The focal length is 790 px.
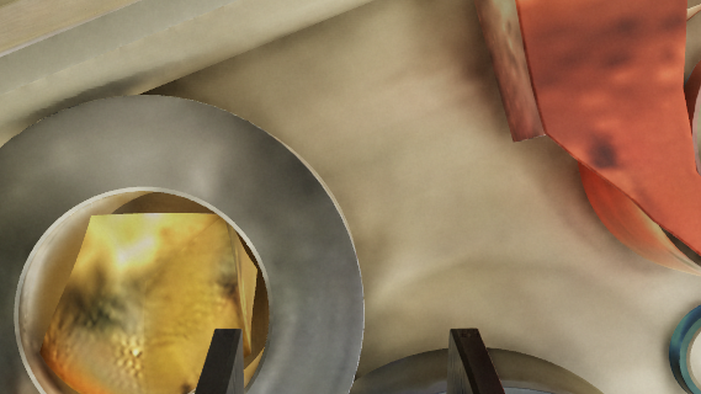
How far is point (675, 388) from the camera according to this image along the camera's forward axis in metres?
0.291

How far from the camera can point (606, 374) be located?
0.950 feet

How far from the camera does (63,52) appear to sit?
0.199 metres

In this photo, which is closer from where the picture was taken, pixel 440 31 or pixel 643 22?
pixel 643 22

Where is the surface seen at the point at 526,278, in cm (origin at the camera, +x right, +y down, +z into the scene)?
(6.4, 3.0, 28.7)

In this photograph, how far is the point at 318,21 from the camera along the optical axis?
27.8 cm

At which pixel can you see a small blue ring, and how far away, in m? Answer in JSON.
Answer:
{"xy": [688, 334], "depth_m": 0.283}

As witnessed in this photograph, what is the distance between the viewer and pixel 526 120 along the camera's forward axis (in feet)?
0.845

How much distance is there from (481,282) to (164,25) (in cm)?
14.9

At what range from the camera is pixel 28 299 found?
9.44 inches

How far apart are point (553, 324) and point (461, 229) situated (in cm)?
4.9

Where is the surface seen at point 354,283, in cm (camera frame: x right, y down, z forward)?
(0.1, 2.6, 23.4)

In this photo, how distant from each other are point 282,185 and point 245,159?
0.044 feet

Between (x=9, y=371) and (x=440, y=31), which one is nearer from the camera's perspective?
(x=9, y=371)

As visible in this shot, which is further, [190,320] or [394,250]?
[394,250]

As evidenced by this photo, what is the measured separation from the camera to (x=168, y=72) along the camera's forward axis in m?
0.259

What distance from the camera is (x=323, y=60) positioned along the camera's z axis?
0.281m

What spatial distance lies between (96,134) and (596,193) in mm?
167
